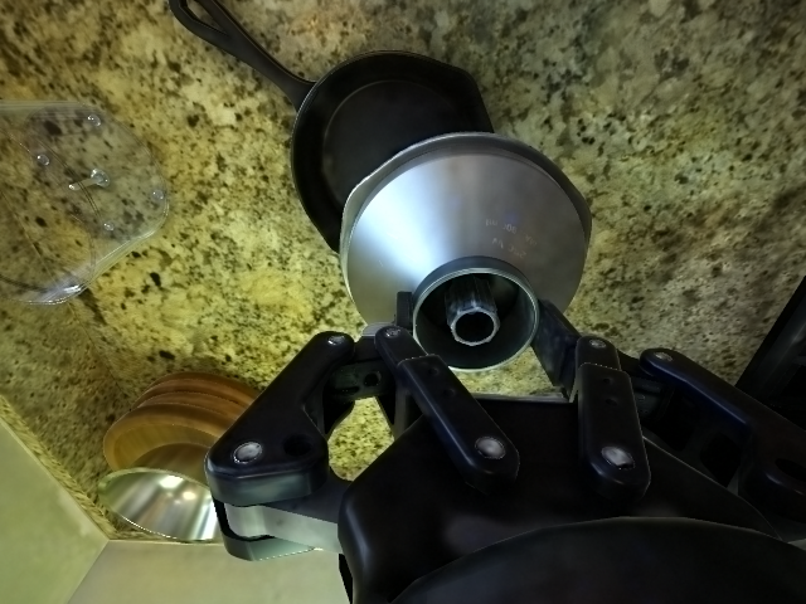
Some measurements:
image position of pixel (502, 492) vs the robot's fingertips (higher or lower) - Lower.
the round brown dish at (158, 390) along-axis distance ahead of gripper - 17.5 centimetres.
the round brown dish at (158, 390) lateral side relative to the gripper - Left.
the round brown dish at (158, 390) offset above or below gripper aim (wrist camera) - Down: 18.7 centimetres.
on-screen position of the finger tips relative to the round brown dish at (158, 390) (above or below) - Above.
